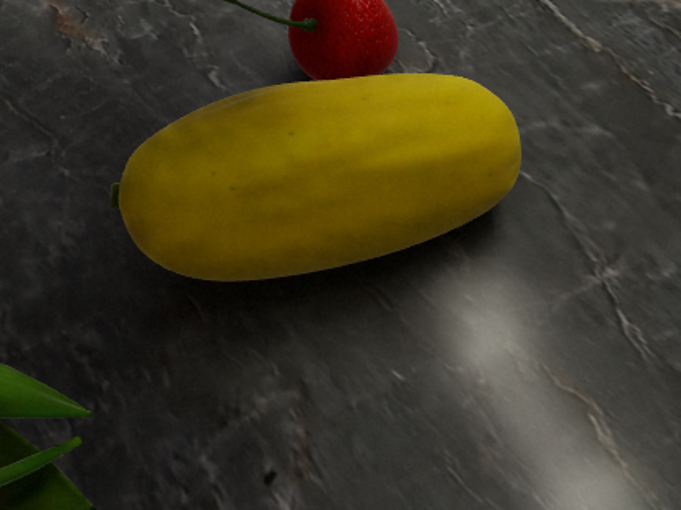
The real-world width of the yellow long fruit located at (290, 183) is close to 5.3 cm.
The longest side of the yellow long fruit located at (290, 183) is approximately 11.7 cm.
